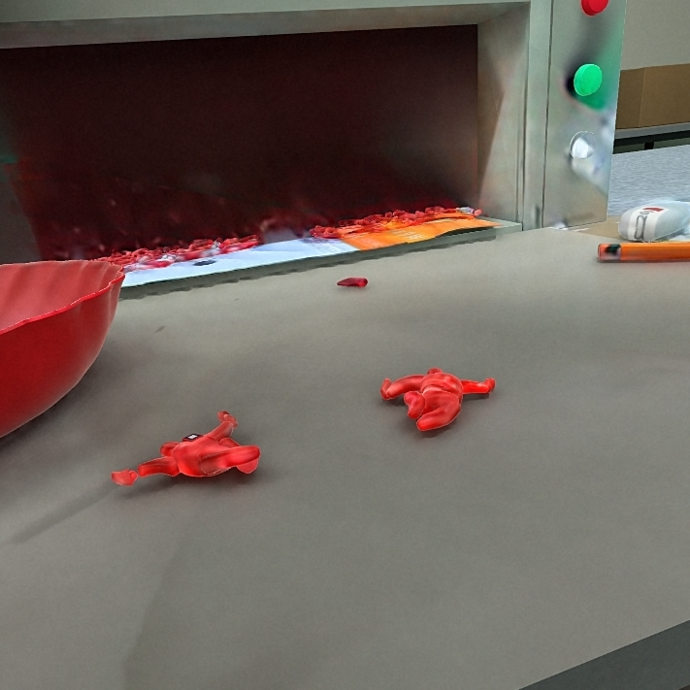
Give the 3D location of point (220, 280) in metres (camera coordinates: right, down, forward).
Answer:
(-0.114, -0.059, 0.487)

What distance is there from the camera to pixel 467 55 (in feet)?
1.913

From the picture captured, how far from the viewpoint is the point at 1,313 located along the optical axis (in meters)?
0.360

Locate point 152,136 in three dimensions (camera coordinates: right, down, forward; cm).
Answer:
(-18.5, -20.0, 51.2)

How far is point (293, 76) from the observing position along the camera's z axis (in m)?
0.534

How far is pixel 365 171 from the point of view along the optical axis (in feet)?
1.928

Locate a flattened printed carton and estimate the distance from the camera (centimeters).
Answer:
(176, 272), 48.2 centimeters

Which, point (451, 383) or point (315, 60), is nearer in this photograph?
point (451, 383)

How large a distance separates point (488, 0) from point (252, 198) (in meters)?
0.284

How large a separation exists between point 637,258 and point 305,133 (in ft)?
1.113

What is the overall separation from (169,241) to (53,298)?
0.206 metres

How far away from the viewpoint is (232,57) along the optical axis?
51.2 centimetres

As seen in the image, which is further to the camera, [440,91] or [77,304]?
[440,91]

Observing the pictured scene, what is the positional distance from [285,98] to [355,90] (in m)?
0.075

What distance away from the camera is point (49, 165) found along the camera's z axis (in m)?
0.492

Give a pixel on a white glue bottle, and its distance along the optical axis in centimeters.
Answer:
(670, 219), 47.4 centimeters

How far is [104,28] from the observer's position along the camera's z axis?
1.393 feet

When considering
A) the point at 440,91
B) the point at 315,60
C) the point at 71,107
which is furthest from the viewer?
the point at 440,91

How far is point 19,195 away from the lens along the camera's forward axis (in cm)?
49.2

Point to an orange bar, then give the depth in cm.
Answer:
(609, 253), 41.8 cm
